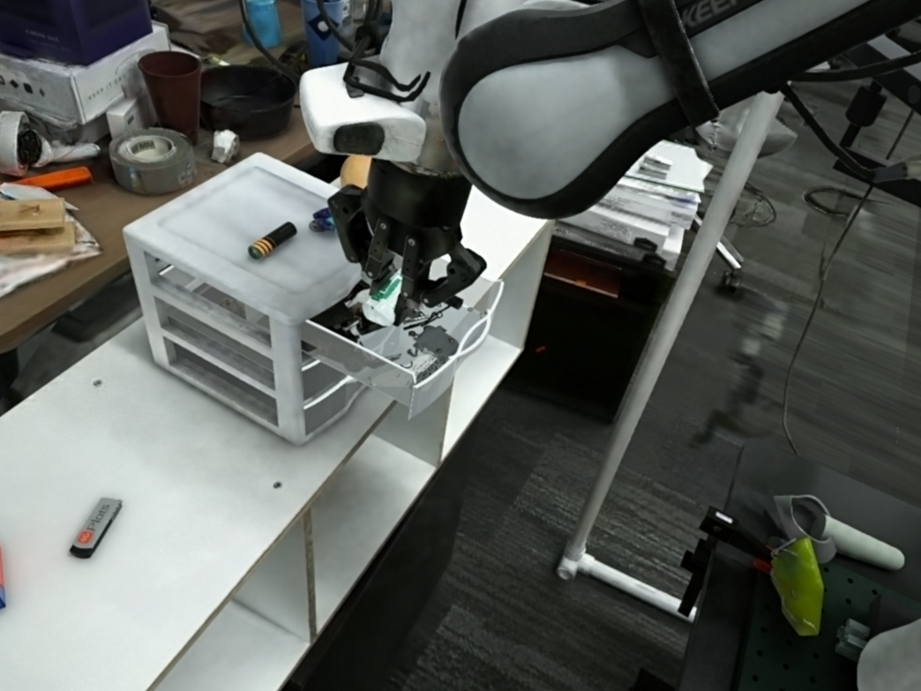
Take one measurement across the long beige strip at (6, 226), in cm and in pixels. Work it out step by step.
Actual size ≈ 7.7 cm
Endpoints: (5, 200), (8, 256)
Size in pixels = sqrt((8 - 5)^2 + (256 - 200)^2) = 56 px
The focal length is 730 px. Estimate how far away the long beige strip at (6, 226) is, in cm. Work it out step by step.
Depth = focal length * actual size / size in pixels = 730 * 7.7 / 56 = 100.4 cm
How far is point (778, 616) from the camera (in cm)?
71.8
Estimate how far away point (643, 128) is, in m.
0.318
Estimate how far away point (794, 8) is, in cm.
27.9
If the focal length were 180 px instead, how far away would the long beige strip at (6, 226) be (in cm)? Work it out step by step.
Depth = focal length * actual size / size in pixels = 180 * 7.7 / 56 = 24.8 cm
